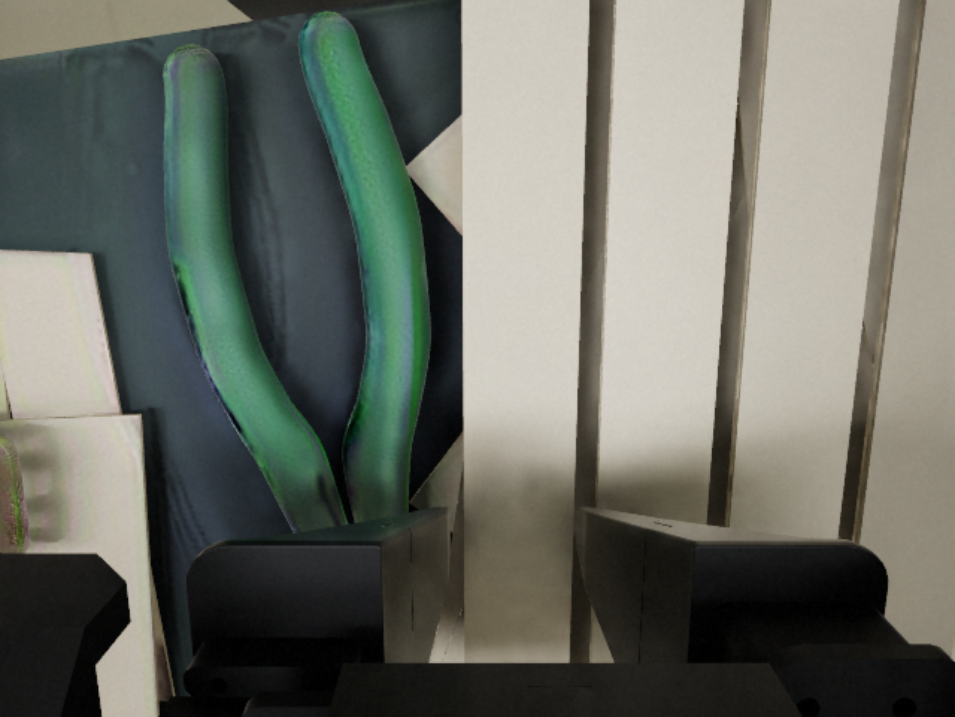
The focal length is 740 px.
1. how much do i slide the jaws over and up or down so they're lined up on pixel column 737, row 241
Move 0.054 m to the right and 0.068 m up to align with pixel column 737, row 241.
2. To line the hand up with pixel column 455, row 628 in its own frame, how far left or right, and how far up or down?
To center pixel column 455, row 628 on the tool axis, the gripper moves 0.015 m to the left and 0.034 m down.
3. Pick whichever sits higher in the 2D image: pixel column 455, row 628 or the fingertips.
The fingertips are higher in the 2D image.
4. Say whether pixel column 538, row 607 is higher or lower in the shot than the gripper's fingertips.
Pixel column 538, row 607 is lower in the shot.
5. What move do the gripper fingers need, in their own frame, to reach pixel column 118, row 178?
It needs 0.096 m to the left, 0.082 m up and 0.015 m forward.
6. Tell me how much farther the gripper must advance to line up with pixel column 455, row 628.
Approximately 0.008 m.
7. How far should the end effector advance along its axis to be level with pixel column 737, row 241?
Around 0.010 m forward.
